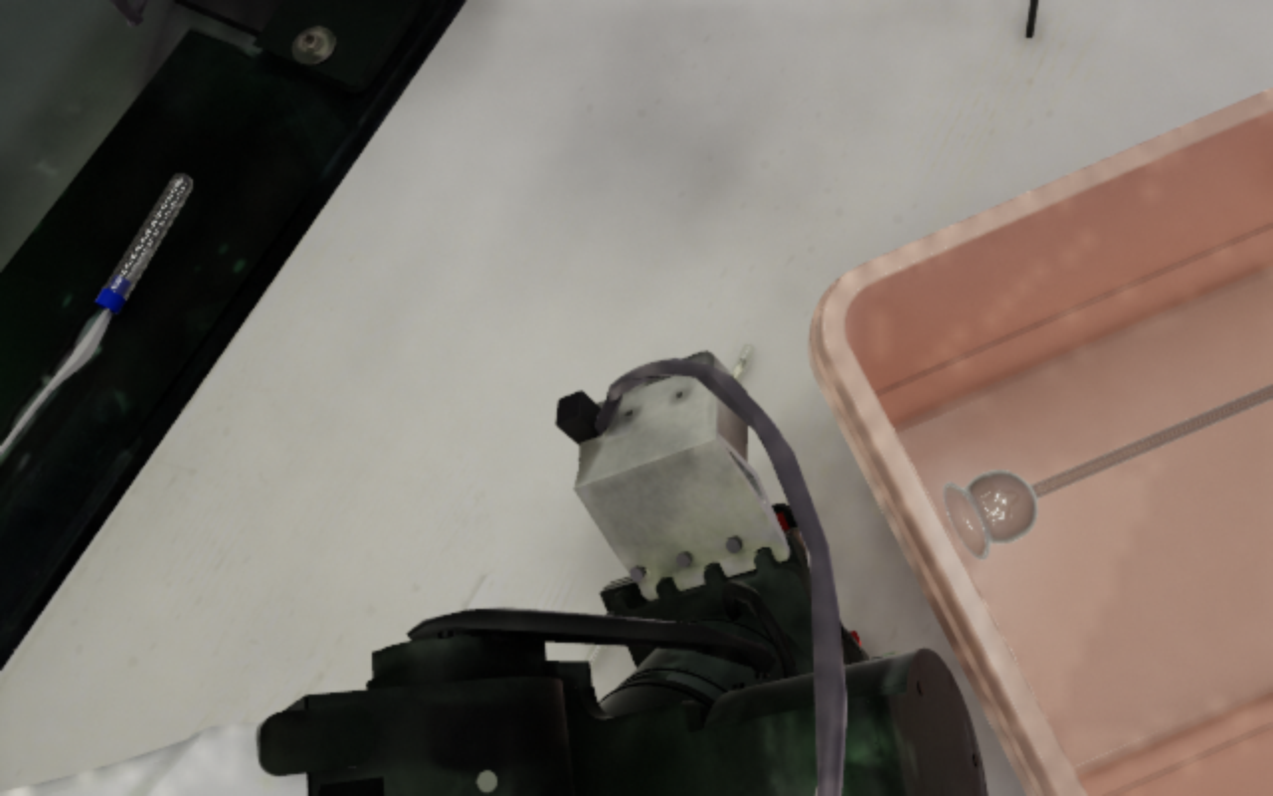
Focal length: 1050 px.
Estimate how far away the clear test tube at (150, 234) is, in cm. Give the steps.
Real size ≈ 7.3 cm
Edge pixels: (116, 292), (186, 175)
Size in pixels = √((186 - 116)² + (292 - 175)²) = 136 px
Distance from the camera = focal length · real size / size in pixels = 1050 · 7.3 / 136 = 56.4 cm
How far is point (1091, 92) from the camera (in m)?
0.536
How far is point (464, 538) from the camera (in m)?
0.495
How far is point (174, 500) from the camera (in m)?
0.519
